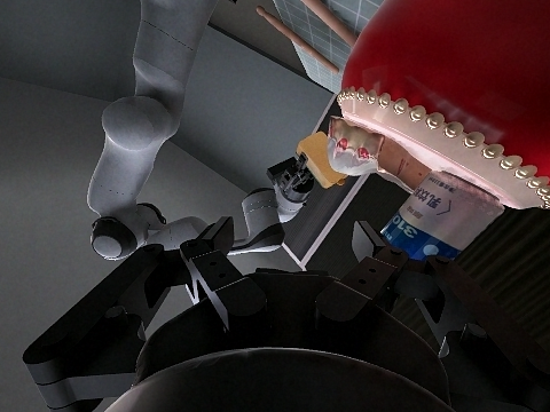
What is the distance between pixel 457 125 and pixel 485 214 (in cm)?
9.2

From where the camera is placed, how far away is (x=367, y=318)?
65mm

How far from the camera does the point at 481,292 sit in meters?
0.074

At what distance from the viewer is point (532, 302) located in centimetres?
56.0

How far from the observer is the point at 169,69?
46.5 centimetres

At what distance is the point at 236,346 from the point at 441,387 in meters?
0.051

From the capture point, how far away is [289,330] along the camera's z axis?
0.063 meters

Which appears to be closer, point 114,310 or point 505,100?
point 114,310

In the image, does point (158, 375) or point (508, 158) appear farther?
point (508, 158)

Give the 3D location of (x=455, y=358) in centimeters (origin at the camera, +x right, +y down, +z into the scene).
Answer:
(5.3, 4.5, 5.9)

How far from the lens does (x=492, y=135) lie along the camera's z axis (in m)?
0.119

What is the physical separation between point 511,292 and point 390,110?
2.769ft

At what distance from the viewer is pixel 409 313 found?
2.709 feet

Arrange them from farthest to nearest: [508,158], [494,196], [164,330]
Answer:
[494,196] > [508,158] > [164,330]

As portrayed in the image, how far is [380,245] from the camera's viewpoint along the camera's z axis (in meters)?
0.109

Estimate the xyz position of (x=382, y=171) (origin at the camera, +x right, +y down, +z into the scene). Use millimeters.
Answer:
(112, -36, 214)

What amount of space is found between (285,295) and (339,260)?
128.0 cm
